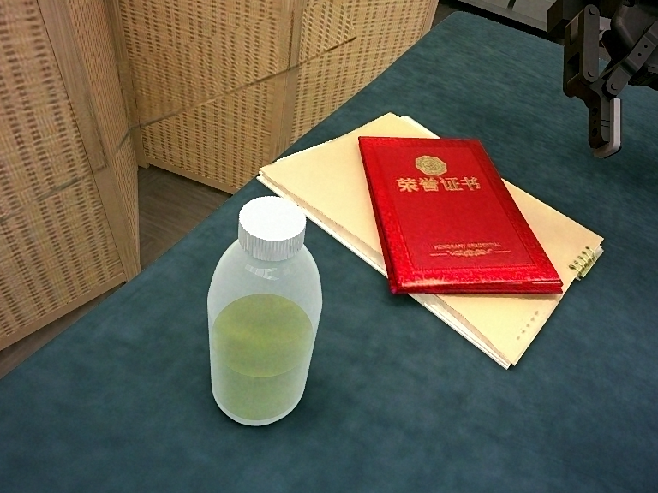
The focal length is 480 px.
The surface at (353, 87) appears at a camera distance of 141.1 centimeters.
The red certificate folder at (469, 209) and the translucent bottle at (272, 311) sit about 29.9 centimeters from each other.
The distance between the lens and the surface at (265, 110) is 133.2 centimeters.
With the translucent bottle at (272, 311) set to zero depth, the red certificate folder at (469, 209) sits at 23.8 centimeters.
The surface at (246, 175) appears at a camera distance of 149.9 centimeters.
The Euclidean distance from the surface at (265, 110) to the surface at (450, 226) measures 99.4 centimeters.
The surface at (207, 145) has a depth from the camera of 147.8 centimeters.
